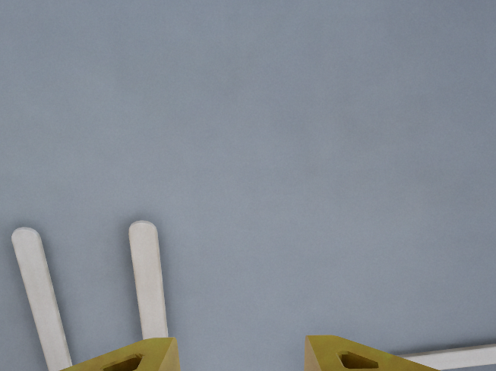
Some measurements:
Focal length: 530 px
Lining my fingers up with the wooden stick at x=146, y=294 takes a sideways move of 1 inch to the left.
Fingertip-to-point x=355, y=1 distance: 3 inches.
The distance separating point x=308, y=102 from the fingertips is 2 inches.
